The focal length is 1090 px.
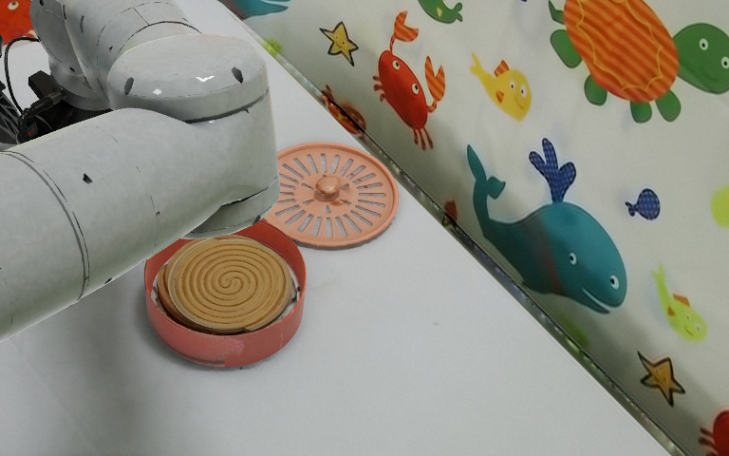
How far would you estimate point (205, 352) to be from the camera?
1.024m

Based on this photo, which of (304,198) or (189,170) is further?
(304,198)

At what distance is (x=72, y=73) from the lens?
0.957m

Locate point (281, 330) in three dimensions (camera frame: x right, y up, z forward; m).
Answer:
(-0.079, -0.097, 1.036)

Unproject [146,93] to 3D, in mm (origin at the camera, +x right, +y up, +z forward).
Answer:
(-129, 80, 646)

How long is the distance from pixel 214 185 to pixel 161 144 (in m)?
0.044

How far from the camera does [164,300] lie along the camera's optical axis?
1.044 meters

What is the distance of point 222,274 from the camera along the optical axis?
3.503 ft

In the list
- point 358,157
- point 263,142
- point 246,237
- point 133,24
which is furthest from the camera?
point 358,157

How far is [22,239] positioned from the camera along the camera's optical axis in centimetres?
55.2

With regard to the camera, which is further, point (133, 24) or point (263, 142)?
point (133, 24)

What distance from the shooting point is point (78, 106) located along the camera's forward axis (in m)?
1.015

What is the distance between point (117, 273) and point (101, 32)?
26.9 centimetres

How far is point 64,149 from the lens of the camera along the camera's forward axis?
59.0cm

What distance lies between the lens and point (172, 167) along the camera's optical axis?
2.036 ft

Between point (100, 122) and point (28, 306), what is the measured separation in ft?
0.390

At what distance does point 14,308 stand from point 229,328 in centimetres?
47.5
